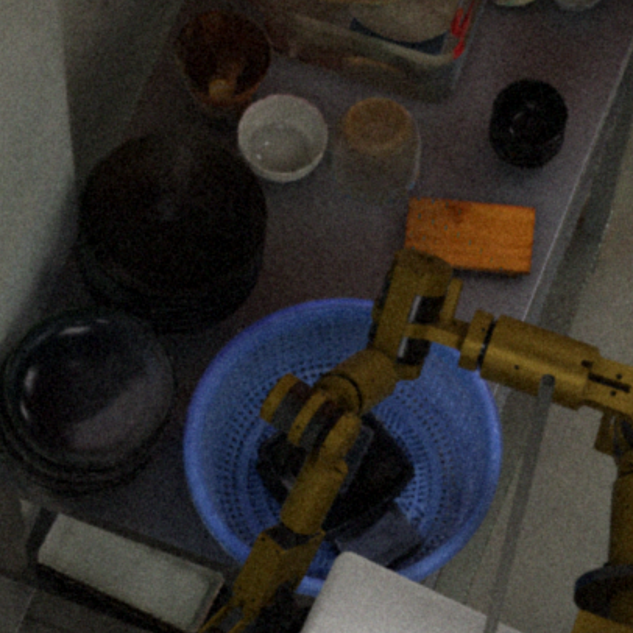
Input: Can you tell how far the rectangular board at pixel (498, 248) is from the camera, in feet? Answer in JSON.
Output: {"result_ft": 15.0}
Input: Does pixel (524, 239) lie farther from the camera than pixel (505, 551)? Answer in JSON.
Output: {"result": true}
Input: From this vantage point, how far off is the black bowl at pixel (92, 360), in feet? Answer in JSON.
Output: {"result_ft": 14.3}
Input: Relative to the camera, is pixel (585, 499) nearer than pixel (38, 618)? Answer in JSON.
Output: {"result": false}
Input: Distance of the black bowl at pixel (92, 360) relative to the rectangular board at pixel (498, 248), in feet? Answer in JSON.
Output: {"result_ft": 1.9}
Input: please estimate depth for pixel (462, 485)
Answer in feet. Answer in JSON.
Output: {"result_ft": 14.6}
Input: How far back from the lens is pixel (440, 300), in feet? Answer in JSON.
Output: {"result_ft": 13.7}
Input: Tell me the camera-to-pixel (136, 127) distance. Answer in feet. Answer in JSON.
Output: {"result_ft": 15.3}
